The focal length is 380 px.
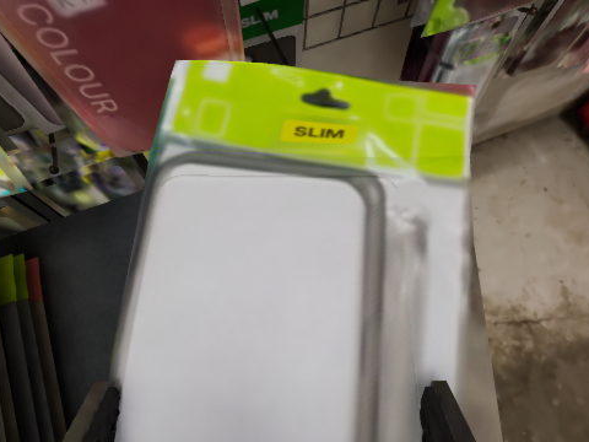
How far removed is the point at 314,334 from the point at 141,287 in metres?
0.06

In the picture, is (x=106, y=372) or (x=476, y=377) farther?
(x=106, y=372)

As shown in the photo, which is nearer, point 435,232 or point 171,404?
point 171,404

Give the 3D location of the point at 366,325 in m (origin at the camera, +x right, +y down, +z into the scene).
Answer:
(0.022, 0.032, 0.118)

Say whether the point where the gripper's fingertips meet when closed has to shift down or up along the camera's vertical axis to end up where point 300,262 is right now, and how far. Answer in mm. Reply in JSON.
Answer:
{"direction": "up", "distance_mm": 42}

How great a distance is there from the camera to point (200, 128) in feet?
0.45

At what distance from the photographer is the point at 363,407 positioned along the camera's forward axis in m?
0.11

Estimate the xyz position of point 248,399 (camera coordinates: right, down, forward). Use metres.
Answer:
(-0.013, 0.052, 0.110)

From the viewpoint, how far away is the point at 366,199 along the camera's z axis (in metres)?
0.13

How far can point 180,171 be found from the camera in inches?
5.14

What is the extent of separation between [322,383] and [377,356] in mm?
18

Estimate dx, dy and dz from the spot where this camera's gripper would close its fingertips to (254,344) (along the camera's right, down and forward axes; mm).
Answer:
(-5, -18, 3)

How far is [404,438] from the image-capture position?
10.8cm

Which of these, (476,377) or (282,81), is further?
(282,81)

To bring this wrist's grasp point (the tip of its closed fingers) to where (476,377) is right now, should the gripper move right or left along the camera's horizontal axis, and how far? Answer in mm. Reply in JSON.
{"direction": "right", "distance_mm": 61}

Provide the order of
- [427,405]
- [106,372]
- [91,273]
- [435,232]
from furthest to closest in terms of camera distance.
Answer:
[91,273]
[106,372]
[435,232]
[427,405]

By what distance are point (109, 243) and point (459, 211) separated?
0.916 ft

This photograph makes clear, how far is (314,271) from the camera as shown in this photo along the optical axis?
0.12 meters

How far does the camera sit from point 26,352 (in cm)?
25.8

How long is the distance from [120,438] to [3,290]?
0.730ft

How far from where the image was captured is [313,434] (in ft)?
0.36

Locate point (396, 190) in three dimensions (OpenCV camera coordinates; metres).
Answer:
(0.034, -0.010, 0.130)

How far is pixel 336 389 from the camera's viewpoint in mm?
113

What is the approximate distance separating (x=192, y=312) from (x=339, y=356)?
47 mm

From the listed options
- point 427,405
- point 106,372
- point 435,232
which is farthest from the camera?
point 106,372

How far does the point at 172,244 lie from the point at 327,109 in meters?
0.08

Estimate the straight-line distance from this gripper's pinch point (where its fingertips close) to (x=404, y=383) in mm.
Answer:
40
